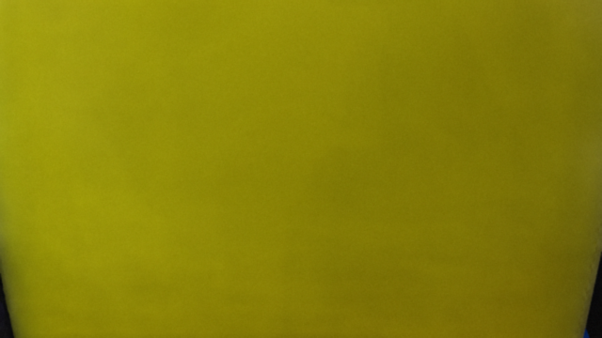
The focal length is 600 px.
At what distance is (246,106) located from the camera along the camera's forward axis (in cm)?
7.2

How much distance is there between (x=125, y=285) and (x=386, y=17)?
1.97 inches

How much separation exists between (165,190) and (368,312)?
0.103 ft

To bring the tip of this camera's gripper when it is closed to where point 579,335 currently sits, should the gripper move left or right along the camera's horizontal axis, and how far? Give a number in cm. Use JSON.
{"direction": "right", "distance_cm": 3.5}

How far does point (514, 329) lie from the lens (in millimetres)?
79

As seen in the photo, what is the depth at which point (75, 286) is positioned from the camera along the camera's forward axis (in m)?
0.085

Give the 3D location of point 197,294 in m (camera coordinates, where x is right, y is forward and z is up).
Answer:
(-0.014, 0.083, -0.017)

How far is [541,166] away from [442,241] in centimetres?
1.5

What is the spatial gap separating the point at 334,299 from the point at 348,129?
0.024 m

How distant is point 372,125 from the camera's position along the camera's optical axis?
0.234 feet

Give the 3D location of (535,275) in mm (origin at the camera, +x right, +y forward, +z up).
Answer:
(29, 76, -13)

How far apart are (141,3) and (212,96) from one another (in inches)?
0.52

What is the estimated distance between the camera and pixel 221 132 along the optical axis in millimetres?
74

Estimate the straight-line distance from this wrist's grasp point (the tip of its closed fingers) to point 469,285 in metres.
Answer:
0.031

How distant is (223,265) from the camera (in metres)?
0.081

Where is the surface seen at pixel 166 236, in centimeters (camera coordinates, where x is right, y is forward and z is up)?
(-1.8, 8.0, -0.9)

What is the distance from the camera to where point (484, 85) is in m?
0.068

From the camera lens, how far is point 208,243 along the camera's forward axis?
8.0 centimetres

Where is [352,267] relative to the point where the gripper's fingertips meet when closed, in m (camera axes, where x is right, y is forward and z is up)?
(0.005, -0.022, 0.002)

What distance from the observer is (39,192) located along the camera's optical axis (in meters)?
0.080

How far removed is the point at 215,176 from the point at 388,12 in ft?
0.094
